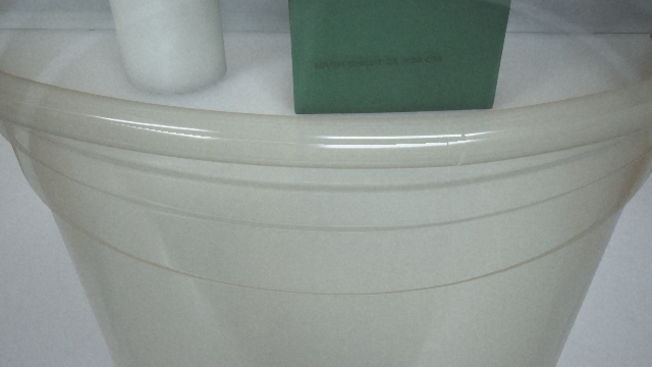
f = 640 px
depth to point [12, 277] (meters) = 0.26
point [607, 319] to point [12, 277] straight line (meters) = 0.23
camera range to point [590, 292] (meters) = 0.25
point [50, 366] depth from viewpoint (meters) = 0.22
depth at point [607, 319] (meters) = 0.24
